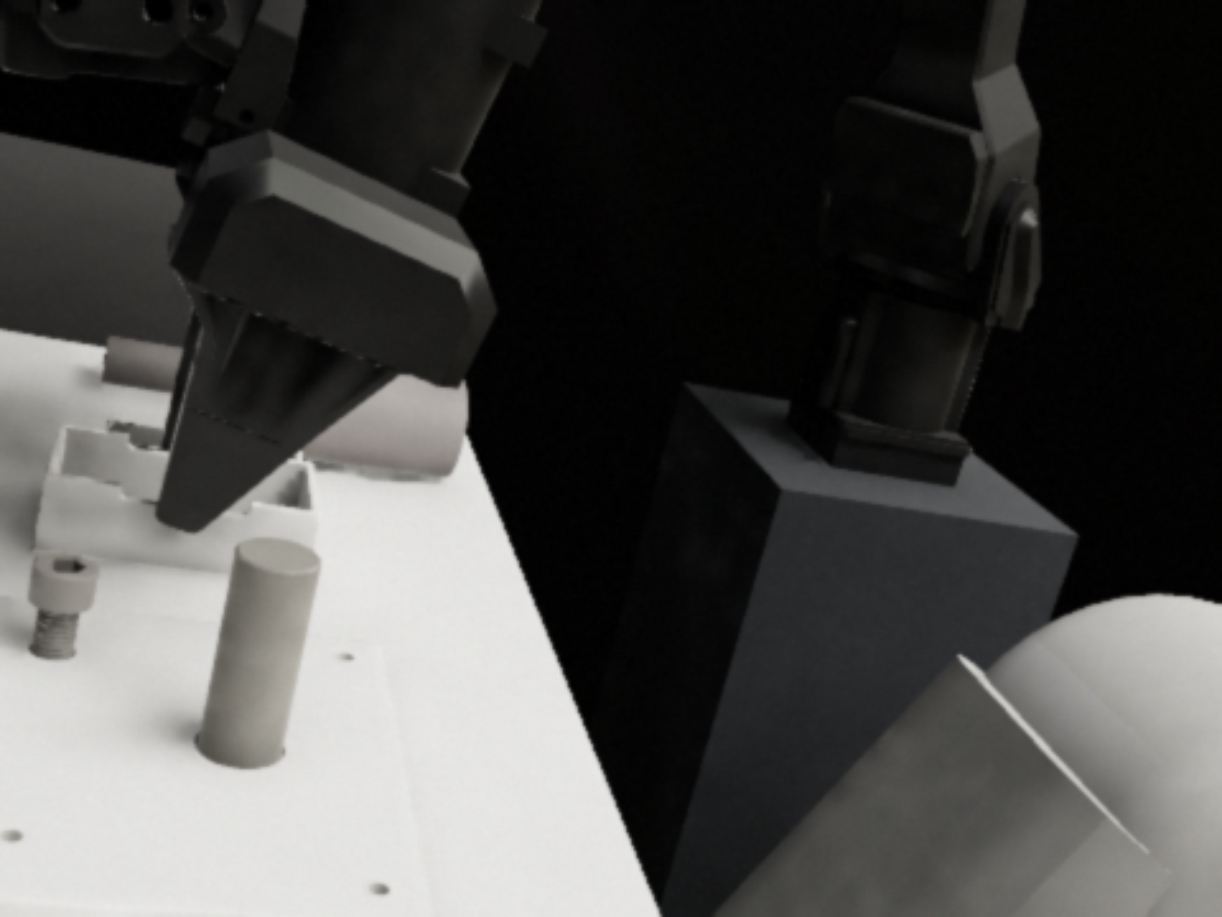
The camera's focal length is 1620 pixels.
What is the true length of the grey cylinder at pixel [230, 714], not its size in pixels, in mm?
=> roughly 45 mm
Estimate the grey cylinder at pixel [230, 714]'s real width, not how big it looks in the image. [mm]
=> roughly 16 mm
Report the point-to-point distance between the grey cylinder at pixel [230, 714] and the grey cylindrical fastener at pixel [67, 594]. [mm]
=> roughly 46 mm
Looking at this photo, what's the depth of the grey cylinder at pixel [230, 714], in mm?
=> roughly 306 mm
